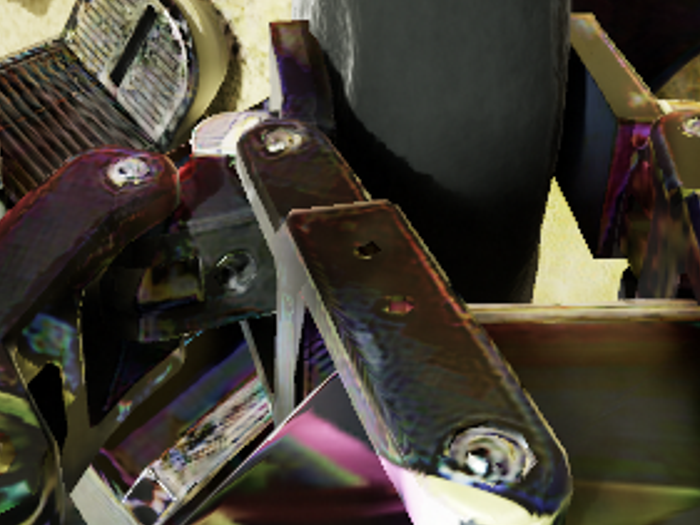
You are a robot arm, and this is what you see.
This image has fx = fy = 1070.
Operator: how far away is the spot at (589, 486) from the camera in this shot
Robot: 87 mm
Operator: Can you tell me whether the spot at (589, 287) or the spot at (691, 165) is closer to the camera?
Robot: the spot at (691, 165)
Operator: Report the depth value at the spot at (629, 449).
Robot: 91 mm
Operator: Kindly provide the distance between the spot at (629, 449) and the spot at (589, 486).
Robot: 6 mm
